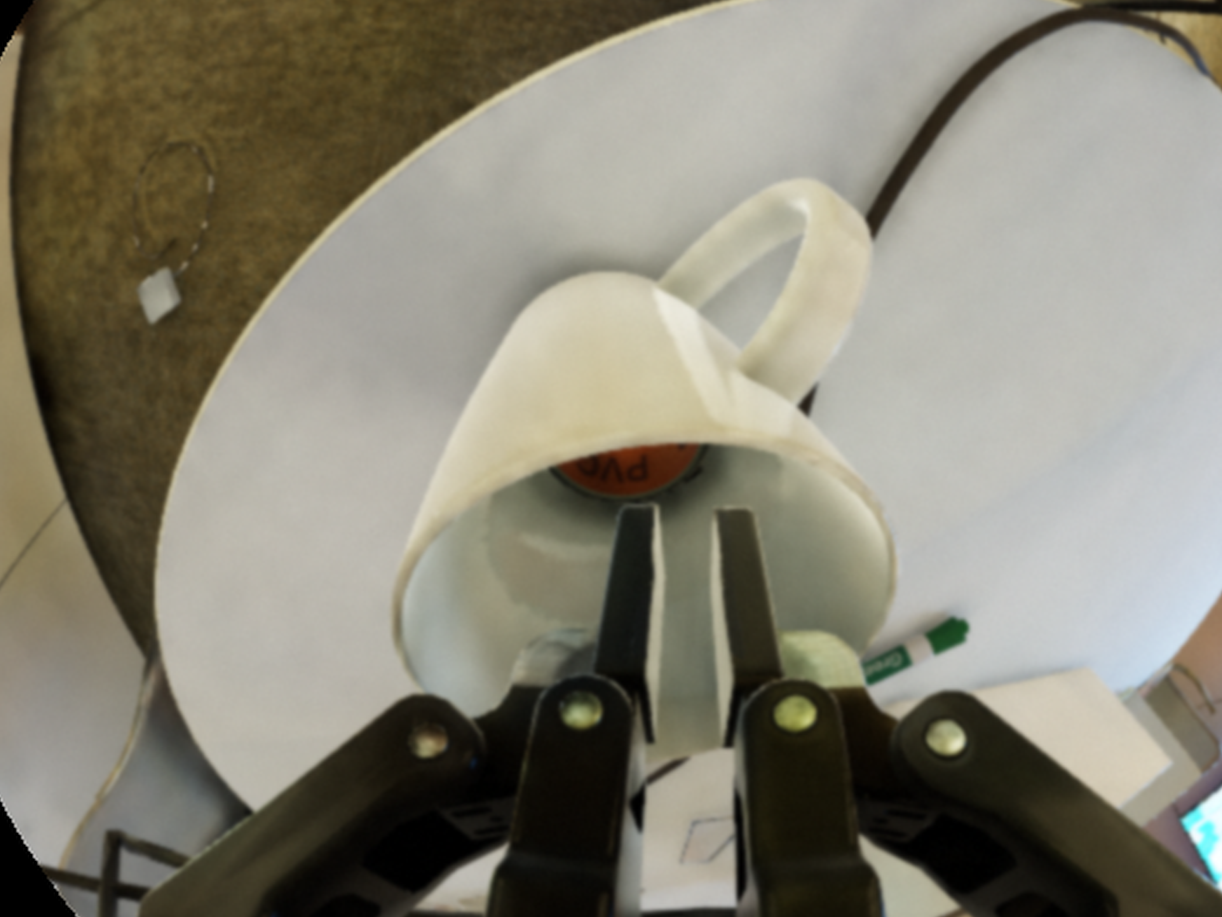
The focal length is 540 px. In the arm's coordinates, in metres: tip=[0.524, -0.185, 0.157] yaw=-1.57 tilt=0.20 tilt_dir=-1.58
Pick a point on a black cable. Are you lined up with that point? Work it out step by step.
Black cable: pixel (1119, 17)
Where the gripper would land: (638, 374)
Offset right in the image ≈ 0.172 m
Offset up in the image ≈ 0.141 m
Image right, in the arm's axes = (cos(yaw), sin(yaw)) = (cos(-1.57), sin(-1.57)) = (0.001, -1.000)
Image up, in the arm's axes = (-sin(yaw), cos(yaw)) = (1.000, 0.001)
Move = offset right × image right + offset up × image up = 0.172 × (0.001, -1.000) + 0.141 × (1.000, 0.001) = (0.141, -0.172) m
New position = tip + move = (0.524, -0.185) + (0.141, -0.172) = (0.665, -0.357) m
Length of the move = √(0.141² + (-0.172)²) = 0.222 m
Lined up (within 0.02 m)? 0.222 ≥ 0.02, so no
